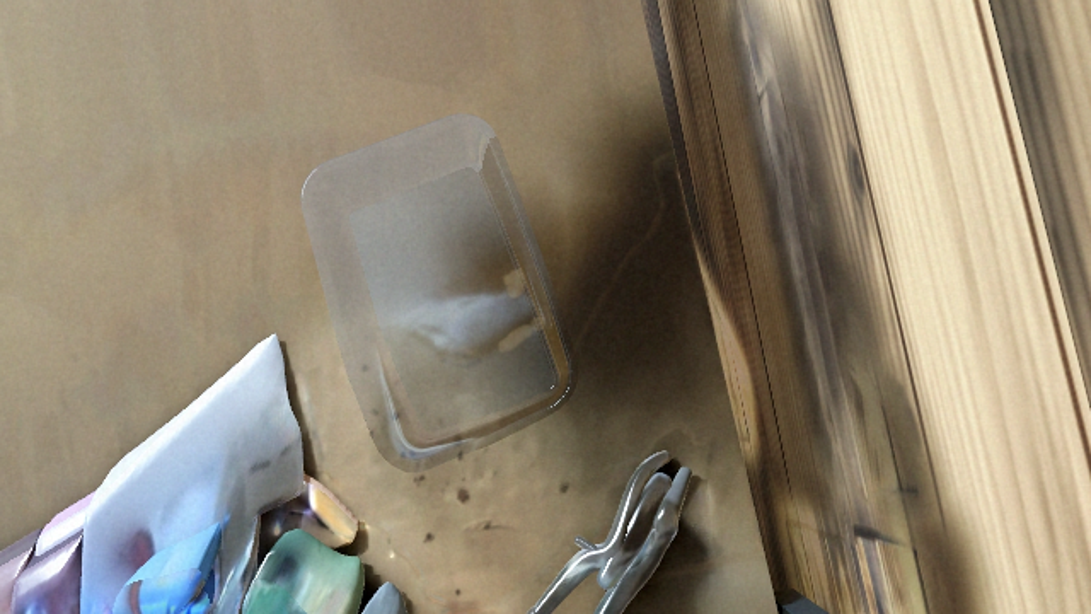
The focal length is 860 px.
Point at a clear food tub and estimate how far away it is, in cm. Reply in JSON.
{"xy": [418, 318], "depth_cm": 54.1}
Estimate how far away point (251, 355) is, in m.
0.531
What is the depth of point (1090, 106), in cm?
28.8
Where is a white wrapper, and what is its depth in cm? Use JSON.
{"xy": [258, 456], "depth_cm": 51.4}
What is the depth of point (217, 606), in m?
0.485
